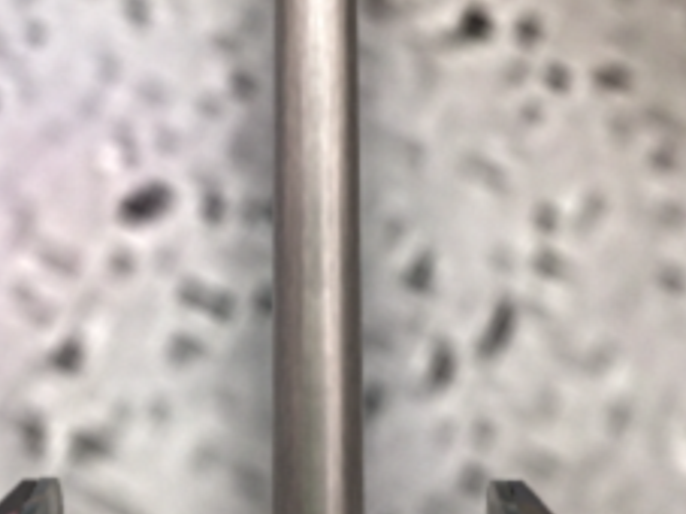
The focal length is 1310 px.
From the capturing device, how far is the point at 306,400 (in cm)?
12.3

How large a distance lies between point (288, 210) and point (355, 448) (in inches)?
0.94

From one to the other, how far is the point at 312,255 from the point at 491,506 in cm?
3.1

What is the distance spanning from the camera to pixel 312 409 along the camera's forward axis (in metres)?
0.122

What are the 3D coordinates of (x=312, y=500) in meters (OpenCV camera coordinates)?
(-0.003, 0.022, 0.120)

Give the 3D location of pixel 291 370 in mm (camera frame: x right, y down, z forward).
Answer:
(-5, 11, 124)

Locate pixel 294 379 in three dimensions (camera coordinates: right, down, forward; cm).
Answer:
(-0.5, 1.1, 12.3)

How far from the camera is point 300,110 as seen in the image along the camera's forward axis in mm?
129

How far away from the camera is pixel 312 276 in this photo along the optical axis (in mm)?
125

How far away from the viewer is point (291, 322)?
0.125 m

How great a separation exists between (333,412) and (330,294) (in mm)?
11

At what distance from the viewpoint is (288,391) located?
0.123 meters

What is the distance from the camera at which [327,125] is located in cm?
12.9

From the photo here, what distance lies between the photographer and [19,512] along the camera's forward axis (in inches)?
3.93

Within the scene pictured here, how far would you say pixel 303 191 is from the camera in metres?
0.127
